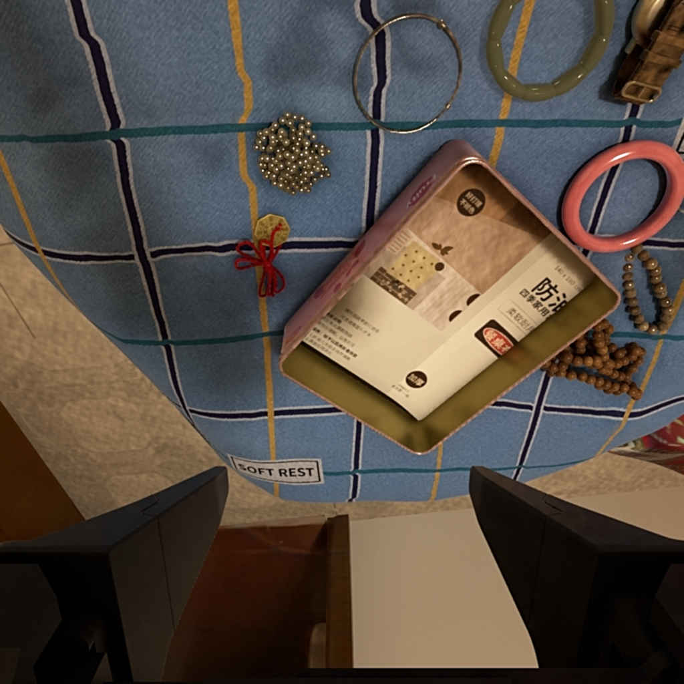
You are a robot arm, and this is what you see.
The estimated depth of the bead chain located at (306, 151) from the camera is 12.0 in.
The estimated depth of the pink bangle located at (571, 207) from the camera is 13.3 in.
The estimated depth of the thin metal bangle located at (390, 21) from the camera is 10.6 in.
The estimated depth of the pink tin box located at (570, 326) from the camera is 14.3 in.
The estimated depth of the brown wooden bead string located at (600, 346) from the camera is 15.2 in.
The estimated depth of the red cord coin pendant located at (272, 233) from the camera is 13.6 in.
